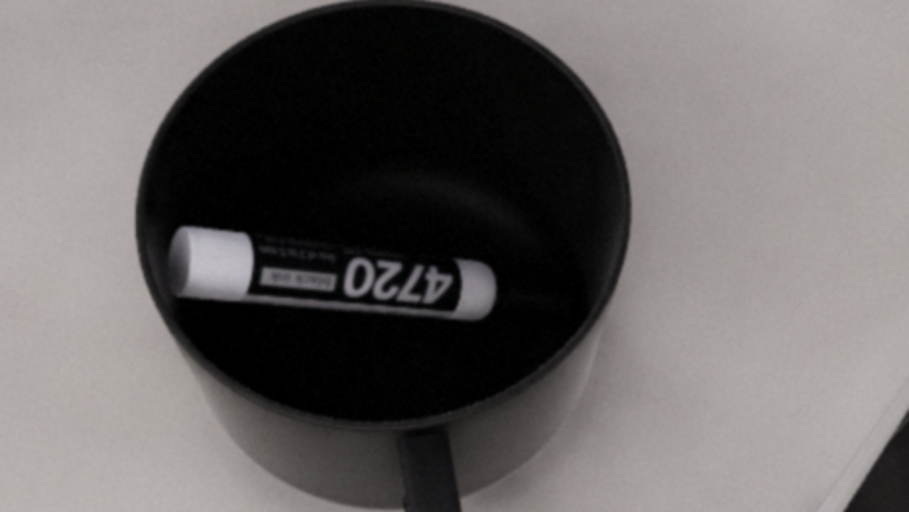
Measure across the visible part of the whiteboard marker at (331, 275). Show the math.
Actual size: about 9.4 cm
Endpoints: (167, 260), (495, 290)
Size in the image = sqrt((495 - 167)^2 + (290 - 260)^2) = 329 px
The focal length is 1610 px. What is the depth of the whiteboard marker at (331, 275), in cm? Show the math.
Distance from the camera = focal length * actual size / size in the image = 1610 * 9.4 / 329 = 46.0 cm
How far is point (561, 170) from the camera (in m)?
0.461
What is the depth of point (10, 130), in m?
0.527
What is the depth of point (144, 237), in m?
0.408
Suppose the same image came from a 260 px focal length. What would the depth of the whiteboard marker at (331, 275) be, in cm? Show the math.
Distance from the camera = focal length * actual size / size in the image = 260 * 9.4 / 329 = 7.4 cm
